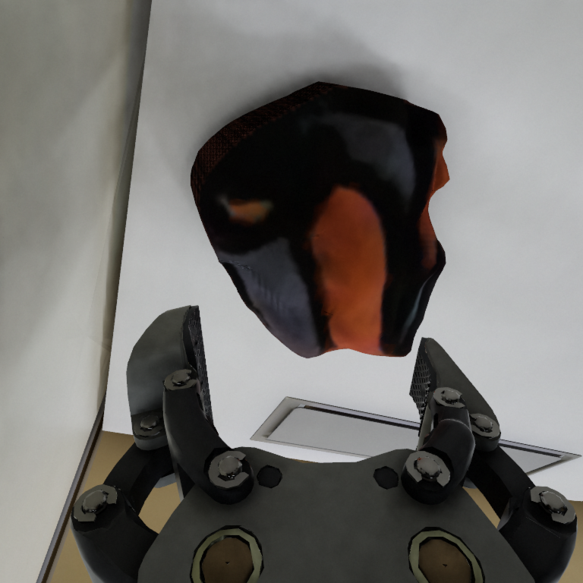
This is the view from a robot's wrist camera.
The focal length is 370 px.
Prompt: please estimate depth for point (x=206, y=137)
[inches] Round it.
Response: about 8 inches

Prompt: Tell me the distance between the camera and point (x=78, y=199). [inches] Round it.
Response: about 7 inches

Prompt: Please compute the straight-line distance between point (x=231, y=199) and point (x=394, y=178). [inches] Round it.
Response: about 3 inches

Prompt: Would you say point (x=450, y=200) is behind point (x=293, y=197), depth-wise, from the camera's view?
Response: yes

Prompt: Which is closer: point (x=355, y=433), point (x=394, y=178)?
Response: point (x=394, y=178)

